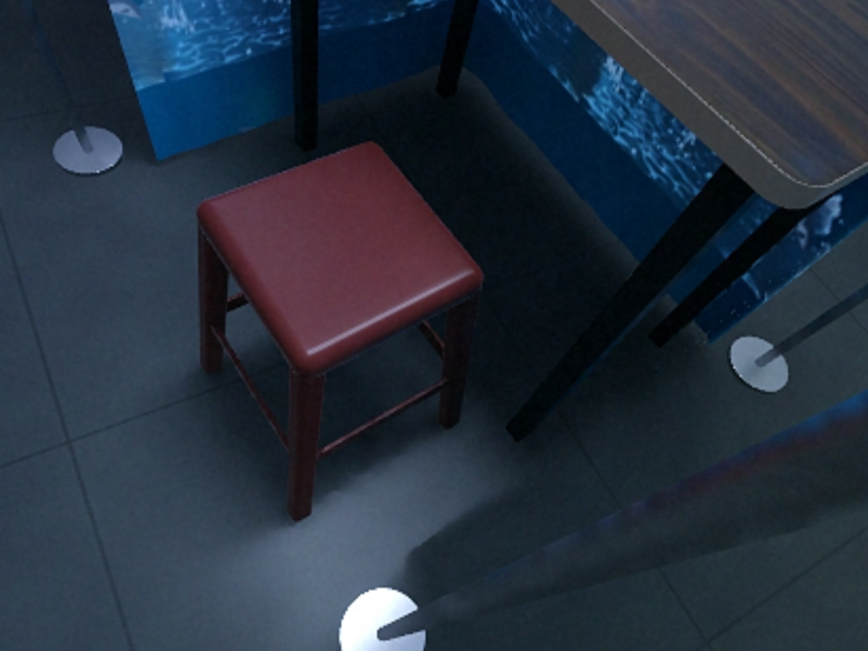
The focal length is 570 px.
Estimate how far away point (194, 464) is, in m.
1.006
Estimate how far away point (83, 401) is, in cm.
102.4
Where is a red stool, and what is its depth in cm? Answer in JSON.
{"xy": [350, 239], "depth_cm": 69.9}
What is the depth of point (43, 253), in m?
1.141
